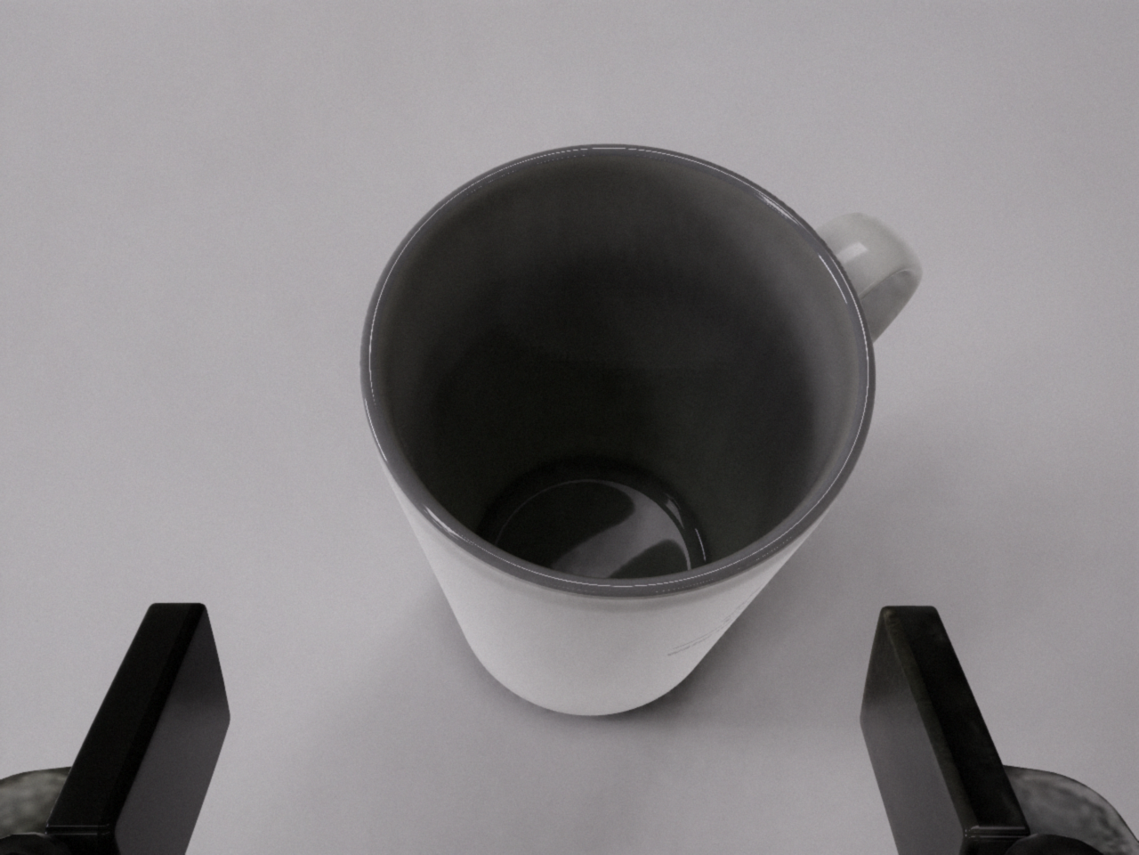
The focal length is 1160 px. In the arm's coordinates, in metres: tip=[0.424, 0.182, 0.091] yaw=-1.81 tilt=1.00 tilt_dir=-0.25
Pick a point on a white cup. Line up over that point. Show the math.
White cup: pixel (553, 366)
Where the gripper would land: (544, 756)
Offset right in the image ≈ 0.000 m
Offset up in the image ≈ 0.076 m
Image right, in the arm's axes = (cos(yaw), sin(yaw)) = (cos(-1.81), sin(-1.81)) = (-0.237, -0.972)
Image up, in the arm's axes = (-sin(yaw), cos(yaw)) = (0.972, -0.237)
Move = offset right × image right + offset up × image up = 0.000 × (-0.237, -0.972) + 0.076 × (0.972, -0.237) = (0.074, -0.018) m
Goal = tip + move = (0.424, 0.182) + (0.074, -0.018) = (0.498, 0.164) m
Distance to move = √(0.074² + (-0.018)²) = 0.076 m
Lined up before the move (within 0.02 m)? 0.076 ≥ 0.02, so no
